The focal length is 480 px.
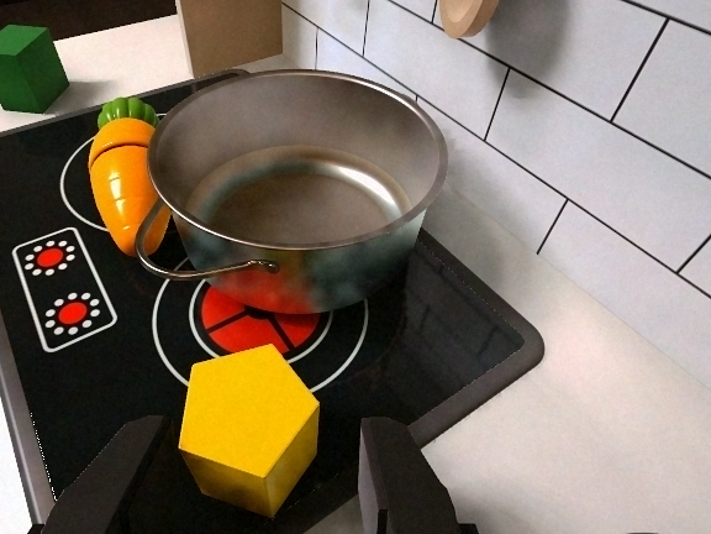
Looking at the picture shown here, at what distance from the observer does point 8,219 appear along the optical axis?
0.223 metres

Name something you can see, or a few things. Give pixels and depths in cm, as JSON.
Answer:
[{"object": "green block", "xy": [15, 62], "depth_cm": 26.2}, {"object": "pot", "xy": [270, 153], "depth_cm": 25.9}, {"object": "yellow block", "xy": [266, 449], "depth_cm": 12.4}]

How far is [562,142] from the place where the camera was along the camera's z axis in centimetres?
20.6

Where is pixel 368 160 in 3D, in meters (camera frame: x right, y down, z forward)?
(0.006, -0.056, 0.254)

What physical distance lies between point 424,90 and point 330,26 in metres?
0.088

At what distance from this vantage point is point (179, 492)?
0.152 m

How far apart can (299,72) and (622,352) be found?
0.190 meters

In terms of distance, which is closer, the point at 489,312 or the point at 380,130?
the point at 489,312

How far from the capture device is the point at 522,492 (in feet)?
0.546

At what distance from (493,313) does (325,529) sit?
0.361ft

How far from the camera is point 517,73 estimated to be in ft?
0.685

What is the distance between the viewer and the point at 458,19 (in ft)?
0.618

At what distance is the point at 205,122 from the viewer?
0.222 m

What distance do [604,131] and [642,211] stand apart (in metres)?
0.034

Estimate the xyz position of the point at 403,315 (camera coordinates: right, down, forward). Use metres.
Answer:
(0.020, 0.021, 0.206)

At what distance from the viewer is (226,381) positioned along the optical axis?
0.445 feet

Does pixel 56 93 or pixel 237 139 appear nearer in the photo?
pixel 237 139

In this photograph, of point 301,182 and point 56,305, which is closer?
point 56,305
